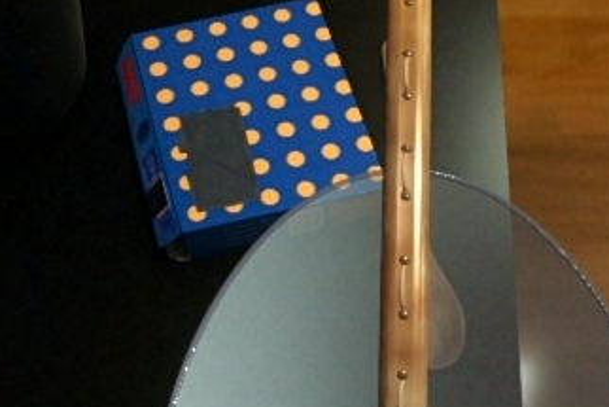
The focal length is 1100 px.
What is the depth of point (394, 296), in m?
0.172
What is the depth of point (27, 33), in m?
0.754
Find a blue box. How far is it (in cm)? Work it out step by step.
Pixel: (241, 148)
Opposite edges: (136, 154), (355, 99)
Size in the image = √((355 - 136)² + (154 - 99)²) = 226 px
Physical size ≈ 17.0 cm
Distance from the camera = focal length × physical size / size in the image = 1100 × 17.0 / 226 = 82.7 cm
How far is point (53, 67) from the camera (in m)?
0.813
